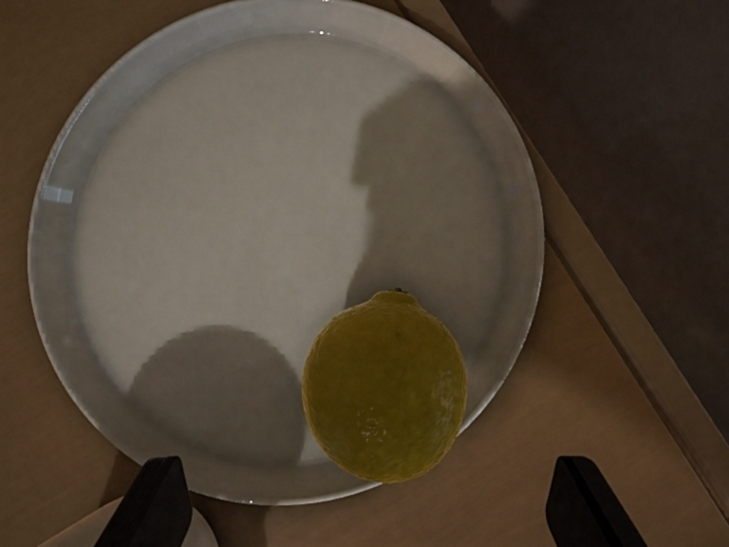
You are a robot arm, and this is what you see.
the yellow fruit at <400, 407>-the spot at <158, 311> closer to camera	The yellow fruit at <400, 407>.
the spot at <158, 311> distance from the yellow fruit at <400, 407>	14.6 cm.
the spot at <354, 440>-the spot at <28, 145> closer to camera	The spot at <354, 440>.
